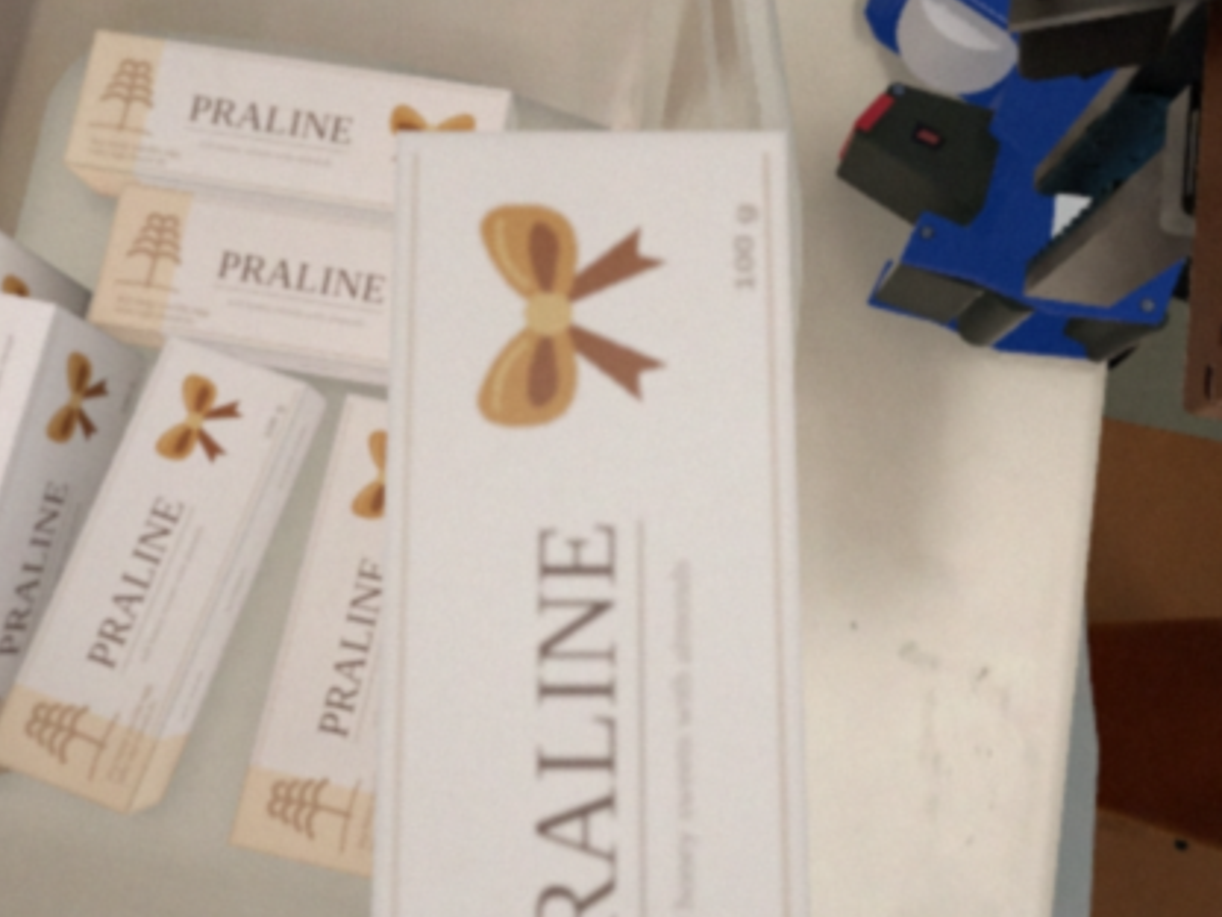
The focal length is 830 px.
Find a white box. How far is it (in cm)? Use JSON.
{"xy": [627, 886], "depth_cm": 9.9}
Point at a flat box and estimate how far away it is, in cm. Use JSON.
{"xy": [177, 530], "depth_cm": 27.7}
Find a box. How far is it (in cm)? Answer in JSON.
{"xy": [180, 107], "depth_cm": 29.5}
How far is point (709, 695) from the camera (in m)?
0.102
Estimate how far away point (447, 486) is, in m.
0.105
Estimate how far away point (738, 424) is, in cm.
10.6
